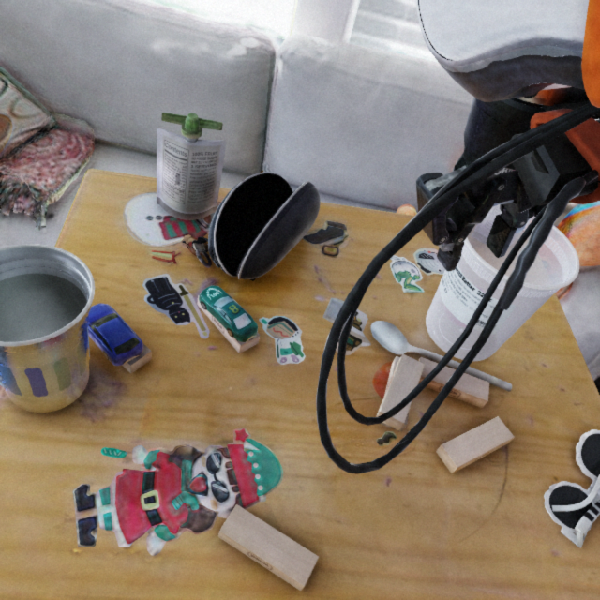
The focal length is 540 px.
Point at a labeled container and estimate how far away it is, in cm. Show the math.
Pixel: (184, 183)
Edges: (156, 171), (220, 181)
Size in pixels = √((220 − 156)² + (181 − 171)²) = 65 px
Real size ≈ 7.3 cm
Distance = focal length × real size / size in pixels = 540 × 7.3 / 65 = 60.6 cm
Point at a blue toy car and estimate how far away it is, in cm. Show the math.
Pixel: (103, 326)
Edges: (97, 346), (125, 321)
Size in pixels = √((125 − 97)² + (346 − 321)²) = 38 px
Real size ≈ 3.3 cm
Distance = focal length × real size / size in pixels = 540 × 3.3 / 38 = 46.9 cm
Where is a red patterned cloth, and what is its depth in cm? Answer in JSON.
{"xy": [66, 157], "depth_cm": 143.7}
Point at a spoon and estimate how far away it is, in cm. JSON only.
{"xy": [382, 336], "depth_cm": 58.0}
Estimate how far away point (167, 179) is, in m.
0.622
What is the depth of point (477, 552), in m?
0.455
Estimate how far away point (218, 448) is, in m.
0.471
